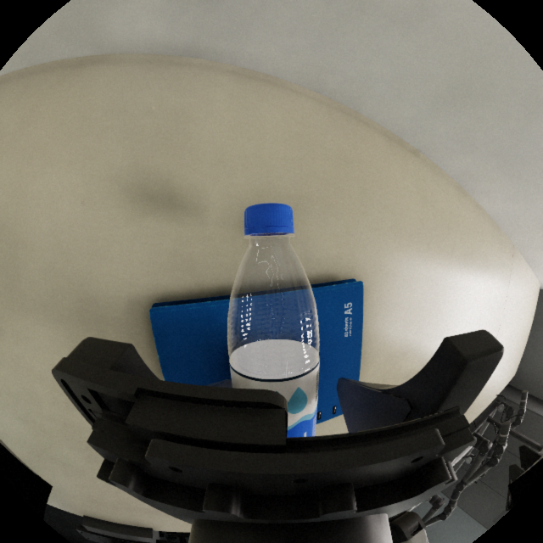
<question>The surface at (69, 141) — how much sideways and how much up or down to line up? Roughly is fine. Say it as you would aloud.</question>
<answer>Eighteen centimetres to the left and eighteen centimetres up.</answer>
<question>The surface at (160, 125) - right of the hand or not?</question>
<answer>No.</answer>
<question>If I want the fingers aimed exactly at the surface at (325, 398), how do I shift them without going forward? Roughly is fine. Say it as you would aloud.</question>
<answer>Four centimetres to the right and seven centimetres down.</answer>
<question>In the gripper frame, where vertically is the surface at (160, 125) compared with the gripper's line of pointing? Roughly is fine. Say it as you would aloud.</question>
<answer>Eighteen centimetres up.</answer>
